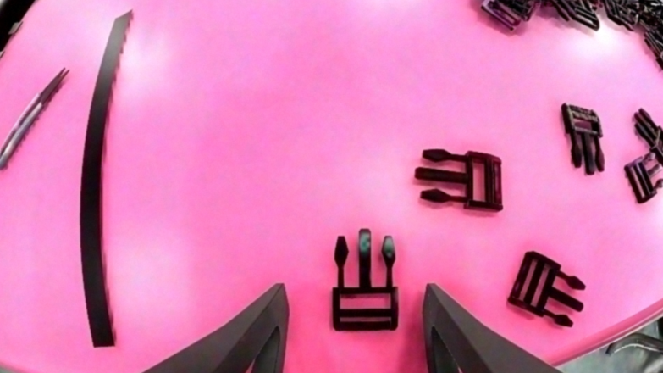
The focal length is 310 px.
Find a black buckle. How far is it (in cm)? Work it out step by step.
Position in the image: (364, 276)
Opposite edges: (364, 228), (365, 330)
Apparent size = sqrt((365 - 364)**2 + (330 - 228)**2) = 102 px
Real size ~ 3.6 cm
Distance = focal length * real size / apparent size = 310 * 3.6 / 102 = 10.9 cm
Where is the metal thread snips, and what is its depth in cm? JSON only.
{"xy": [30, 110], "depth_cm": 12.3}
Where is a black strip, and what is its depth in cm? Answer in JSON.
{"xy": [102, 95], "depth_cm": 12.3}
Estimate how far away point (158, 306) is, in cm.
10.5
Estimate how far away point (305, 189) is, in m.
0.115
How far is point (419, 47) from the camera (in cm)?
12.8
